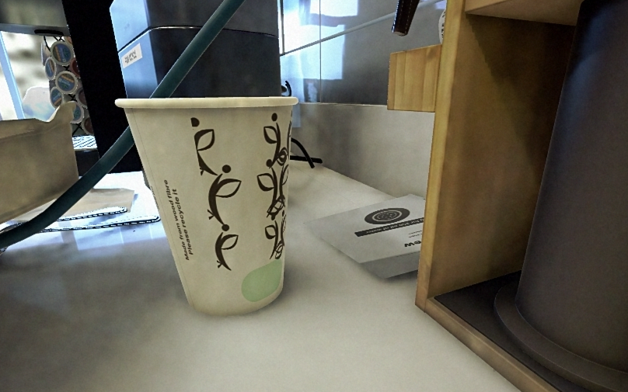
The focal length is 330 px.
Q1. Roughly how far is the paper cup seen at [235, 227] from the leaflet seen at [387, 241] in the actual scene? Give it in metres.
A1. about 0.138 m

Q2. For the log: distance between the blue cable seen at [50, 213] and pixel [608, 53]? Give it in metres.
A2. about 0.270 m

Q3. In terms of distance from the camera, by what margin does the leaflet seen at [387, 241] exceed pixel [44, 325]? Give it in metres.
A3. about 0.080 m

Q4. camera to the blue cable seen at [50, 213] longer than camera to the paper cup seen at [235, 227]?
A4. yes

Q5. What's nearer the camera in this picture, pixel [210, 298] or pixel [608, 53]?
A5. pixel [608, 53]

